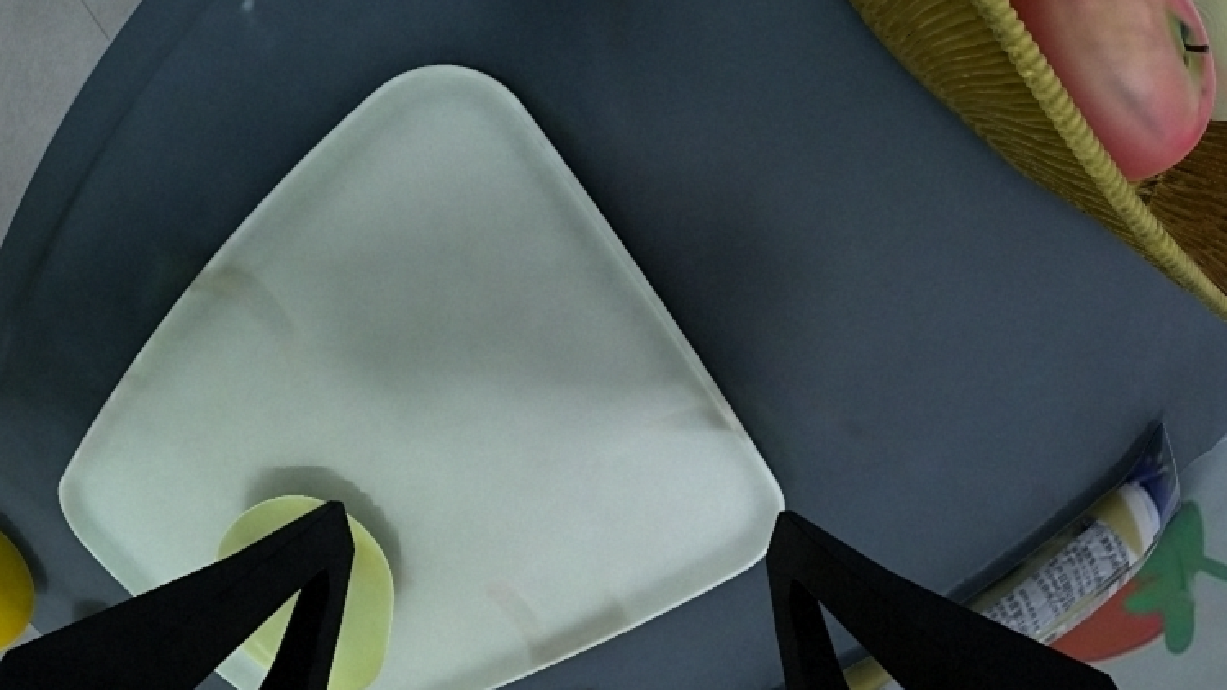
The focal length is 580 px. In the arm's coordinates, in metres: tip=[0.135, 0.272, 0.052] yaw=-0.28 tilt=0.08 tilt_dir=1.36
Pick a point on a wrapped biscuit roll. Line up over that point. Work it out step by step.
Wrapped biscuit roll: at (1065, 595)
Going straight down, the gripper lands at: (566, 366)
Gap right in the image ≈ 0.255 m
Gap up in the image ≈ -0.099 m
Image right, in the arm's axes = (cos(yaw), sin(yaw)) = (cos(-0.28), sin(-0.28)) = (0.961, -0.276)
Image up, in the arm's axes = (-sin(yaw), cos(yaw)) = (0.276, 0.961)
Move = gap right * image right + gap up * image up = 0.255 * (0.961, -0.276) + (-0.099) * (0.276, 0.961) = (0.218, -0.166) m
Target = tip + move = (0.135, 0.272) + (0.218, -0.166) = (0.353, 0.106) m
Length of the move = sqrt(0.218^2 + (-0.166)^2) = 0.274 m
Lined up to begin with (within 0.02 m)? 0.274 >= 0.02, so no
